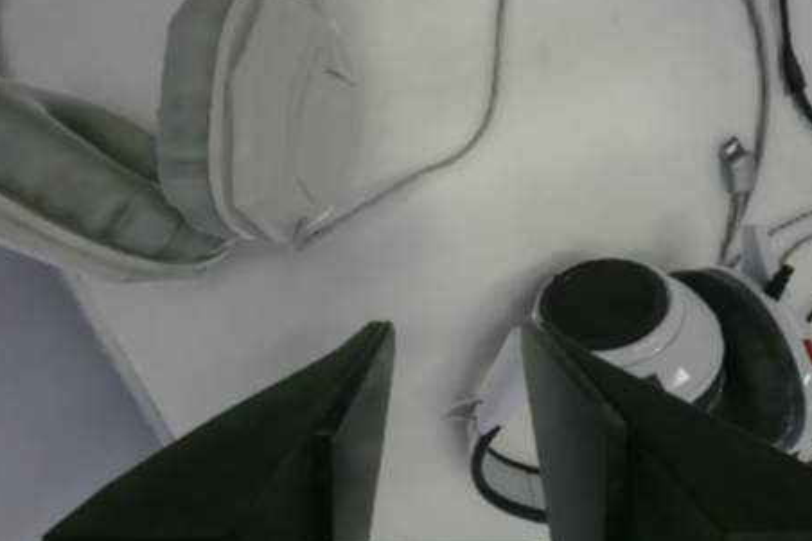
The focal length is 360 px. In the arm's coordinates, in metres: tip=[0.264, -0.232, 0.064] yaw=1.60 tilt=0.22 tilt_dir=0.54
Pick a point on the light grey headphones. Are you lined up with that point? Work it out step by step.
Light grey headphones: at (99, 168)
Spot straight below the gripper: (434, 253)
Offset right in the picture ≈ -0.124 m
Offset up in the picture ≈ 0.062 m
Picture right, in the arm's axes = (cos(yaw), sin(yaw)) = (cos(1.60), sin(1.60)) = (-0.029, 1.000)
Picture up, in the arm's axes = (-sin(yaw), cos(yaw)) = (-1.000, -0.029)
Move = offset right · picture right + offset up · picture up = -0.124 · (-0.029, 1.000) + 0.062 · (-1.000, -0.029) = (-0.058, -0.126) m
New position = tip + move = (0.264, -0.232) + (-0.058, -0.126) = (0.206, -0.358) m
Distance to move = √((-0.058)² + (-0.126)²) = 0.139 m
Lined up (within 0.02 m)? 0.139 ≥ 0.02, so no
